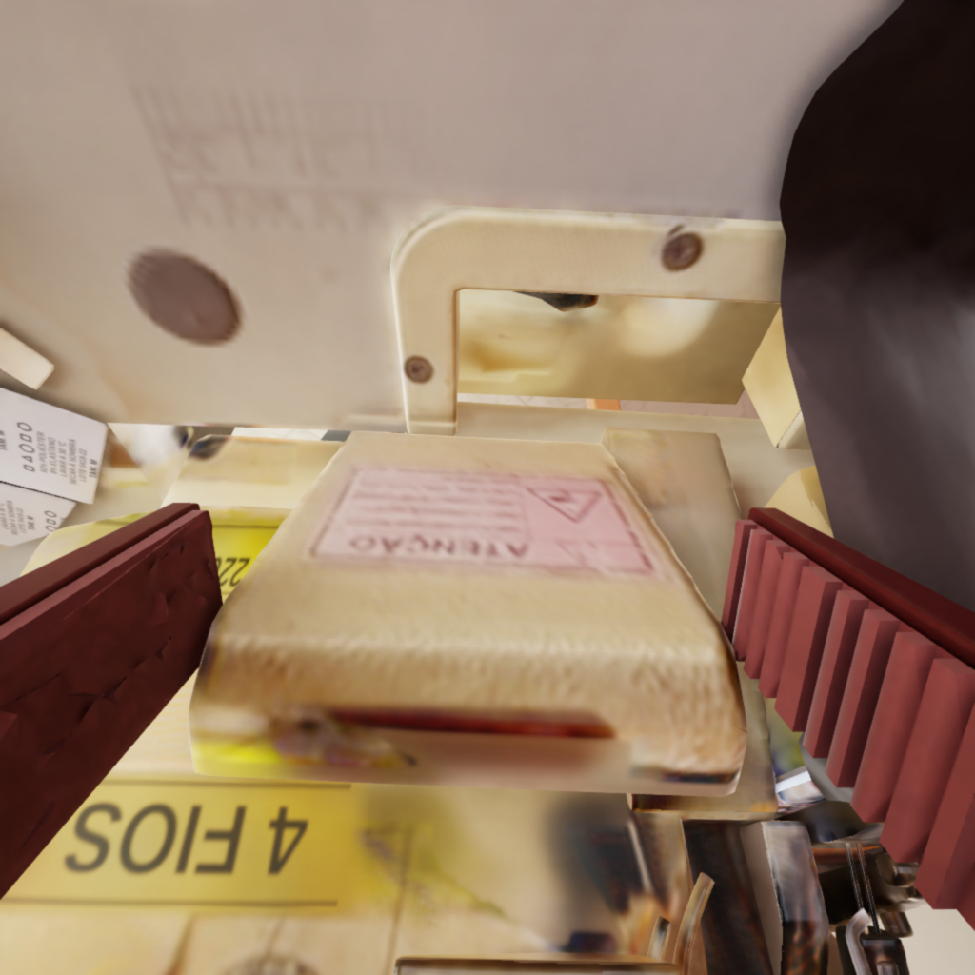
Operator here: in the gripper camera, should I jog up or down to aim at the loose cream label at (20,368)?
Move the hand up.
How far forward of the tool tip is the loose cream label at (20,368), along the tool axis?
Something like 8.0cm.
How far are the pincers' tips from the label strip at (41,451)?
The gap is 17.6cm.
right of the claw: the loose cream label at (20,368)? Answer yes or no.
no
